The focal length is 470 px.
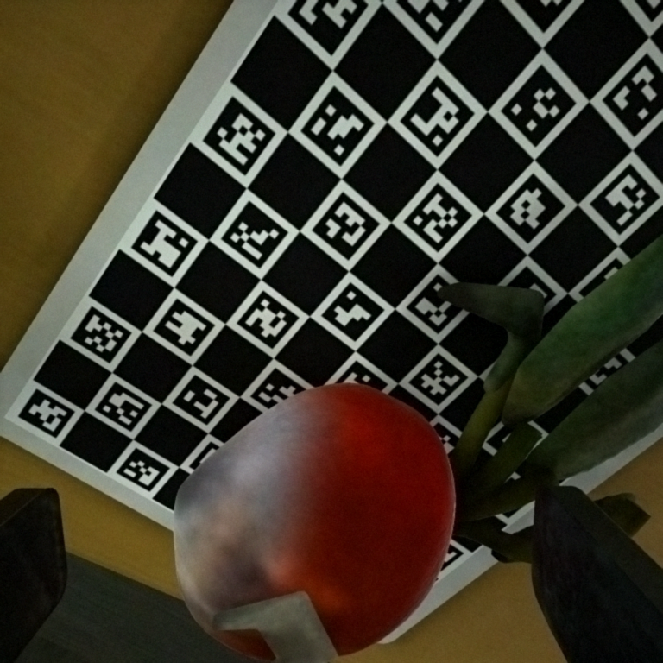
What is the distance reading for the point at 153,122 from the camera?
137 millimetres

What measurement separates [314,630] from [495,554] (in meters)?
0.08

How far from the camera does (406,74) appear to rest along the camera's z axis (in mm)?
127

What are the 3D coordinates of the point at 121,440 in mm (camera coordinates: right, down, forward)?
(-78, 41, 173)

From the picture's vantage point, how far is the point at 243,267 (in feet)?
0.48

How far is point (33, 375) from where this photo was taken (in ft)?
0.53

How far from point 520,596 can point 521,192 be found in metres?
0.19

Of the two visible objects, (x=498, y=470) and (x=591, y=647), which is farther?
(x=498, y=470)

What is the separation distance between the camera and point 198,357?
16.0 cm

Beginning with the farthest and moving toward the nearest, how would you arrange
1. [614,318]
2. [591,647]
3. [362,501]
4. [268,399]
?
[268,399], [614,318], [362,501], [591,647]

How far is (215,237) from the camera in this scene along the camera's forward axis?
0.473 feet

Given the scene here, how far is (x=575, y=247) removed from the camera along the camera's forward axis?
0.15m

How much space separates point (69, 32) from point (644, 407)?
0.20 m

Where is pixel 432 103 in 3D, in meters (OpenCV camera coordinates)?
(0.028, -0.064, 0.130)

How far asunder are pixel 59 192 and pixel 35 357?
57 millimetres

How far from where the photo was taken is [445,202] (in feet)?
0.46

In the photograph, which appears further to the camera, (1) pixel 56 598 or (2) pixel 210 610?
(2) pixel 210 610
